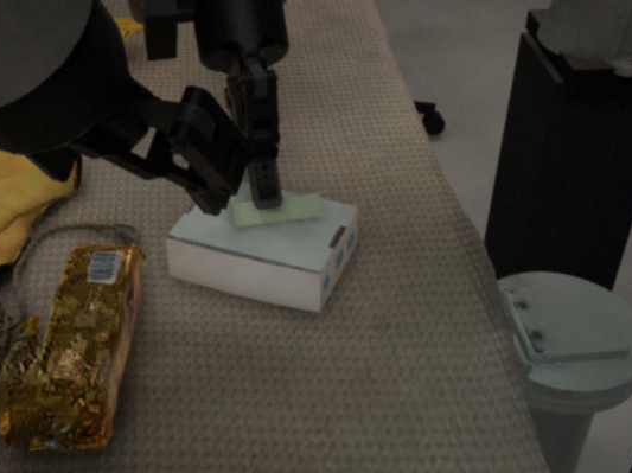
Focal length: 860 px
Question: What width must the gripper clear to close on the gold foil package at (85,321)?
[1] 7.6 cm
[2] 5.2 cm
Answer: 1

